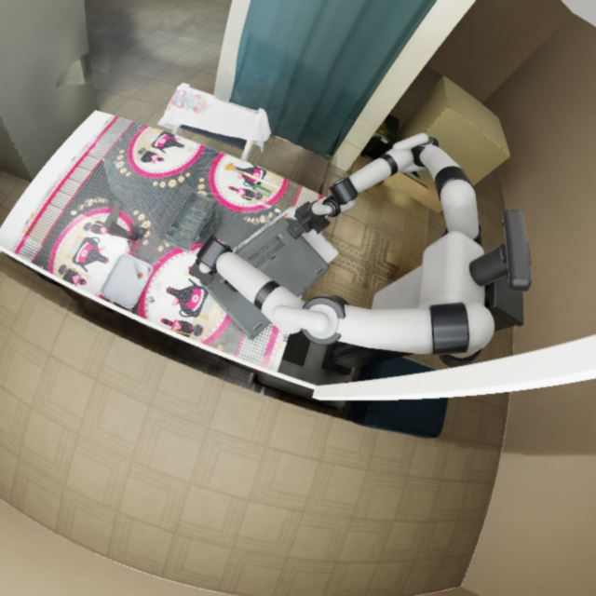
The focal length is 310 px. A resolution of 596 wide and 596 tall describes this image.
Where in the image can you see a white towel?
(224, 120)

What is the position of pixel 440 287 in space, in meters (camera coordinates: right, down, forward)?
(0.291, -0.022, 0.581)

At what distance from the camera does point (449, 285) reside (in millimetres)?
561

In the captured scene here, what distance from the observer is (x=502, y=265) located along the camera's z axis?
49.6 centimetres

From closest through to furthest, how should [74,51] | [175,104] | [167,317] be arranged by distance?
[167,317], [175,104], [74,51]

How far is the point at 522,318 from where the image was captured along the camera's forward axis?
60.0 cm

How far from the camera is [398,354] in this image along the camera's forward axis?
104.9cm

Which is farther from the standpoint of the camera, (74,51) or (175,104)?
(74,51)

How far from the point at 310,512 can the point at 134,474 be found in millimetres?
969

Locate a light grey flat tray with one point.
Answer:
(136, 277)

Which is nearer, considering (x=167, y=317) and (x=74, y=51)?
(x=167, y=317)

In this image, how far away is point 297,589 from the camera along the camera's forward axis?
124.0cm

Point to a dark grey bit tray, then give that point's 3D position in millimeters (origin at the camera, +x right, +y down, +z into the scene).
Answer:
[189,223], at (-333, -228, 889)

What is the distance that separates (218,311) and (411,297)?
538mm

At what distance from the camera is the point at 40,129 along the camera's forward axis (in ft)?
4.052

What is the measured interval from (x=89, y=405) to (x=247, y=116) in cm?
152.8

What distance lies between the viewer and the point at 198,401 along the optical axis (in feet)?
4.777

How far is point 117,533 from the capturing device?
3.546 feet

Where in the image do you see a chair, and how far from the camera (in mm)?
(219,138), 1143 mm

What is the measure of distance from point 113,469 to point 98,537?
44.5 centimetres

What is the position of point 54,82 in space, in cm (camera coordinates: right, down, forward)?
(-147.1, -130.2, 111.4)
